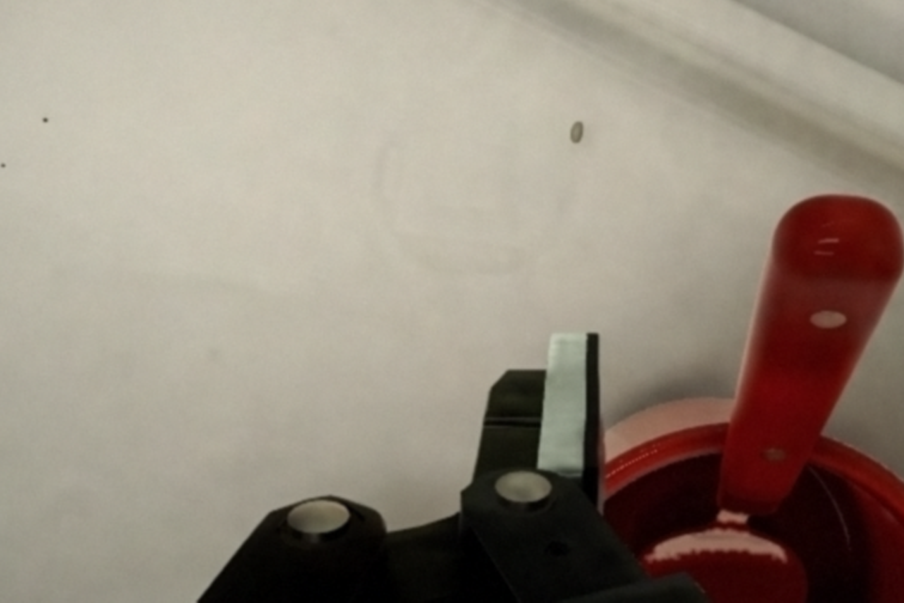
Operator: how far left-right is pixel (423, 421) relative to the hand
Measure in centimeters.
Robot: Left 7cm
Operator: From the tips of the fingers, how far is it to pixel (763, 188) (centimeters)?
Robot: 14cm
